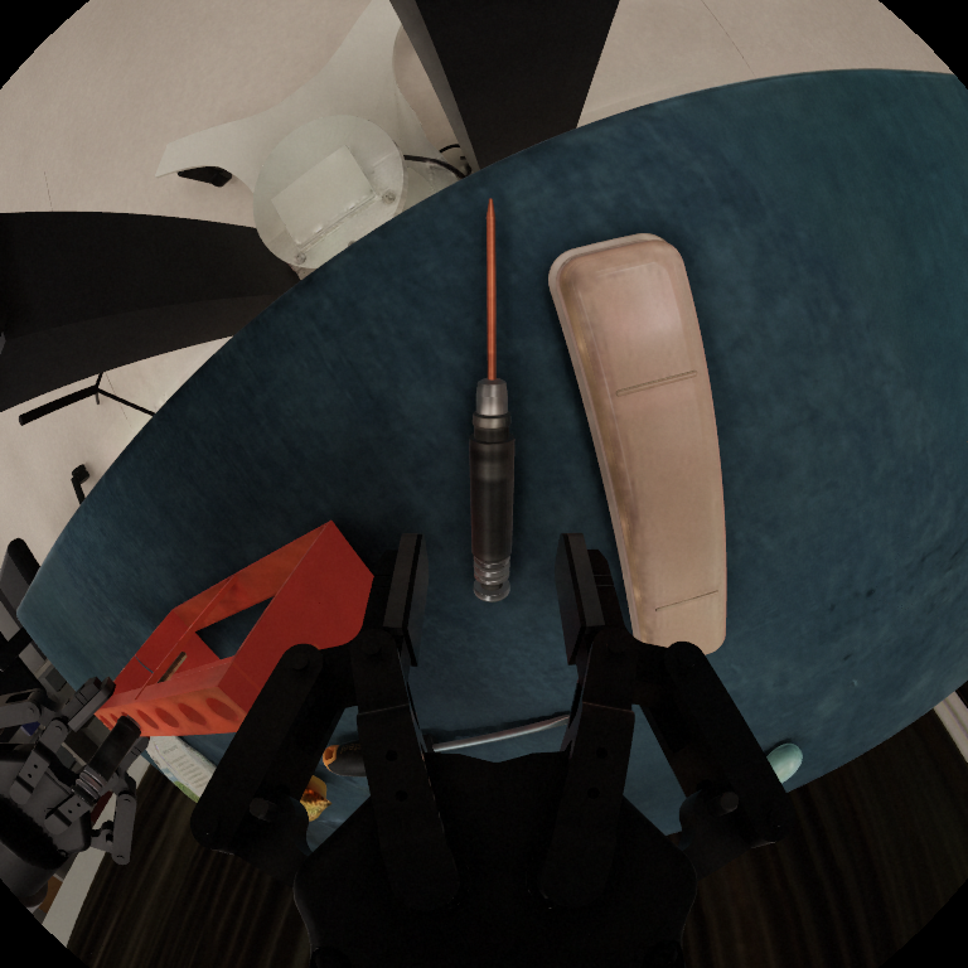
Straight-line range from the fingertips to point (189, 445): 16.7 centimetres.
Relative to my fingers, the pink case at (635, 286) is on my right.
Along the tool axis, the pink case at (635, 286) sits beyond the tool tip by 4.1 centimetres.
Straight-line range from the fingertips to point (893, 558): 25.5 centimetres.
